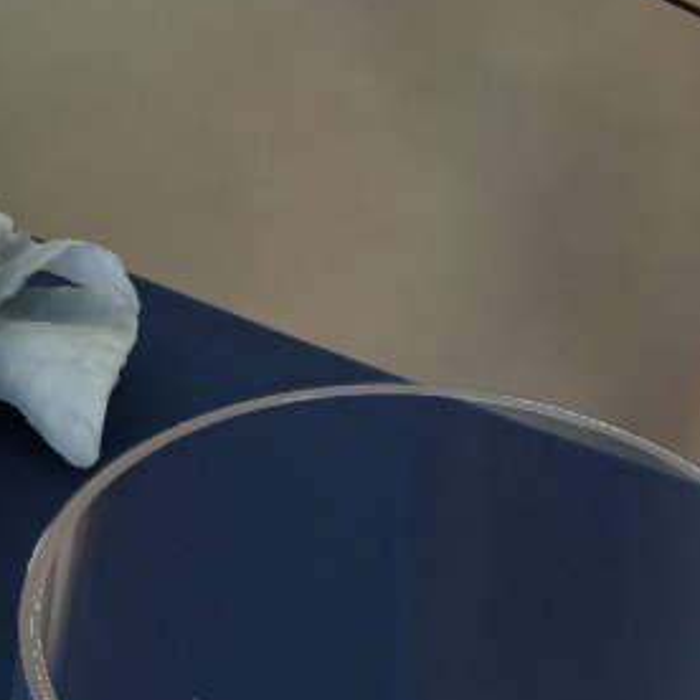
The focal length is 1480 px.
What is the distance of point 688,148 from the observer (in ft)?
3.27

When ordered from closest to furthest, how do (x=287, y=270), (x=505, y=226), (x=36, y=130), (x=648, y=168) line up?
(x=36, y=130) → (x=287, y=270) → (x=505, y=226) → (x=648, y=168)

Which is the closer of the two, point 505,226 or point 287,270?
point 287,270

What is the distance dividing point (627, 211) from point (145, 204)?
15.63 inches

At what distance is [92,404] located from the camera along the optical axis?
13.09 inches

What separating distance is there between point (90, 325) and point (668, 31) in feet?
2.19

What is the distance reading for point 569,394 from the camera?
998 mm

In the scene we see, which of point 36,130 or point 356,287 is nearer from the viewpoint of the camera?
point 36,130

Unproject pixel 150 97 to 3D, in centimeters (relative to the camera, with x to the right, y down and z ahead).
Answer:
(-8.9, -11.2, 66.9)

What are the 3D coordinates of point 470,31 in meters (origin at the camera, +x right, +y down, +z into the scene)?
(0.065, -0.170, 0.805)

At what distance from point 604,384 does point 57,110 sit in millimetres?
508

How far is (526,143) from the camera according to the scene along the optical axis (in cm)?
87.2

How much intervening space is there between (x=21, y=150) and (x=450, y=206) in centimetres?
28.8

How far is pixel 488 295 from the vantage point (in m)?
0.90

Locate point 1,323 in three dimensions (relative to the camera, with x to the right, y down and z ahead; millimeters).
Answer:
(-83, -6, 352)

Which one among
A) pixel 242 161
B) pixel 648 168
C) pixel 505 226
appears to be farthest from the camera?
pixel 648 168

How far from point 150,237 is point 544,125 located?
0.29 meters

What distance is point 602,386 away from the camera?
40.36 inches

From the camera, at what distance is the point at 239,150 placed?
71.7 cm

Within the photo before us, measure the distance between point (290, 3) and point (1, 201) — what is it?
174 mm

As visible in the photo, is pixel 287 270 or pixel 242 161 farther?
pixel 287 270

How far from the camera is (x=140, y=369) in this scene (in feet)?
1.23

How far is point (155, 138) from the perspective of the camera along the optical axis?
679 millimetres
